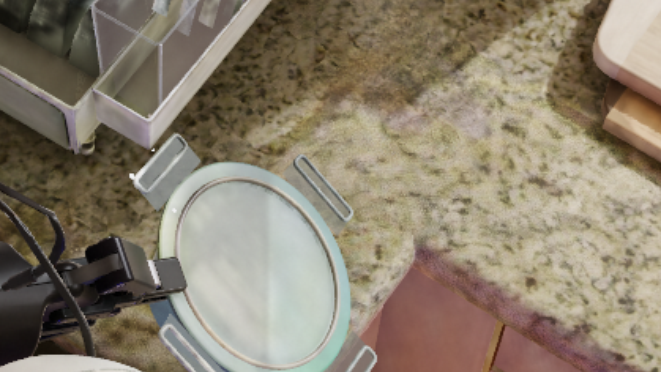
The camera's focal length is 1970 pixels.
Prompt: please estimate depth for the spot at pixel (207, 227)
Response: 1.23 m from the camera.

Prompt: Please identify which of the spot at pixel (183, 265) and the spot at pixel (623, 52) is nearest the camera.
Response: The spot at pixel (183, 265), it seems.

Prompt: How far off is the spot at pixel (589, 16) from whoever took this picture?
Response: That's 1.49 m.

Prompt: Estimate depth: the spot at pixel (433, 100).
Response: Roughly 1.45 m from the viewpoint.

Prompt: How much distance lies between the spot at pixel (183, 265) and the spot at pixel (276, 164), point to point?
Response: Estimated: 0.22 m.

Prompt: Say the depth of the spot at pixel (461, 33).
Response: Somewhere near 1.48 m.

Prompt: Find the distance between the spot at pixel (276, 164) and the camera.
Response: It's 1.41 m away.

